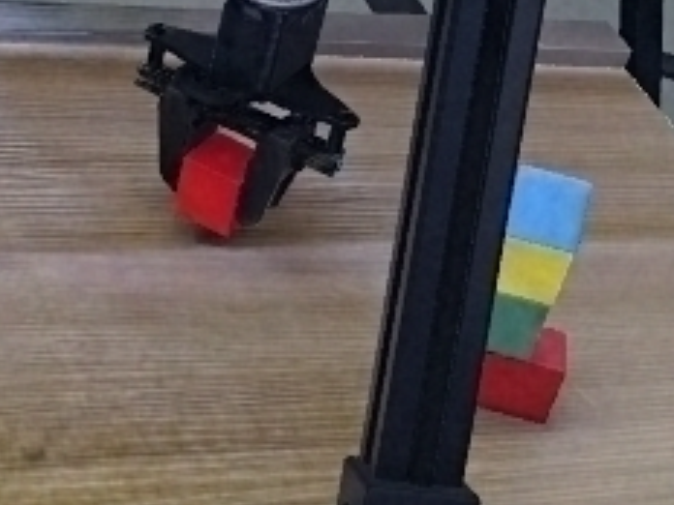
* **the red cube at (196, 201) z distance from camera (mm):** 688
* **the spot at pixel (152, 18) depth (mm):** 834
* **the red cube at (196, 201) → the spot at pixel (152, 18) length (mm):** 183
* **the spot at pixel (140, 15) observed depth (mm):** 833
* **depth separation the spot at pixel (422, 343) to the spot at pixel (178, 97) (mm):** 350
